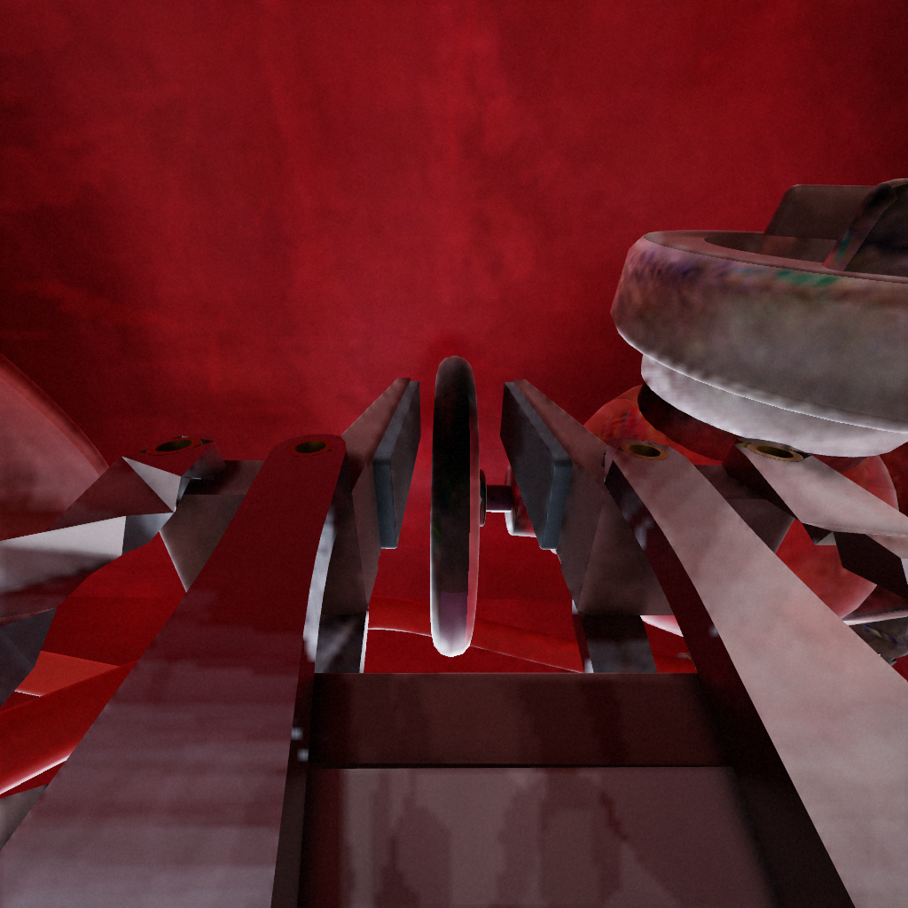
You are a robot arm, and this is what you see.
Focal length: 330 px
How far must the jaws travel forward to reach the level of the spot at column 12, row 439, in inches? Around 1.9 inches.
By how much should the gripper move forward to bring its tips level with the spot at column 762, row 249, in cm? Around 2.8 centimeters.
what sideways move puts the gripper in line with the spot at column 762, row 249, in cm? 10.6 centimeters right.
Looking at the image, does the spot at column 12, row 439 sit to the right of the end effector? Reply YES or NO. NO.
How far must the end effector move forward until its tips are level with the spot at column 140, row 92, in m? Around 0.108 meters.
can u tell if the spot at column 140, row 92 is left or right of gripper Left.
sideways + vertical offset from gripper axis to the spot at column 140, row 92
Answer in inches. 5.9 inches left, 4.8 inches up.
